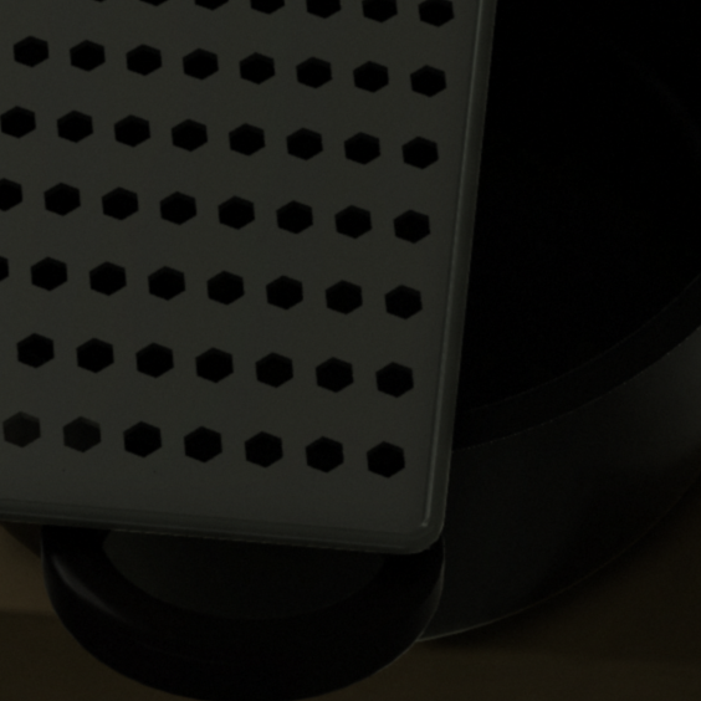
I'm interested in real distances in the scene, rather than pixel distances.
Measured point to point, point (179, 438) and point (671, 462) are 151 mm apart.
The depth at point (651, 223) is 1003 mm.
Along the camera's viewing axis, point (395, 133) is 882 mm out.
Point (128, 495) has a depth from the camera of 828 mm.
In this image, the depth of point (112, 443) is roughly 836 mm.
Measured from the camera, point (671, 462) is 925 mm away.
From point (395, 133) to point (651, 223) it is 143 mm.
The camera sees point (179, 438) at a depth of 836 mm.
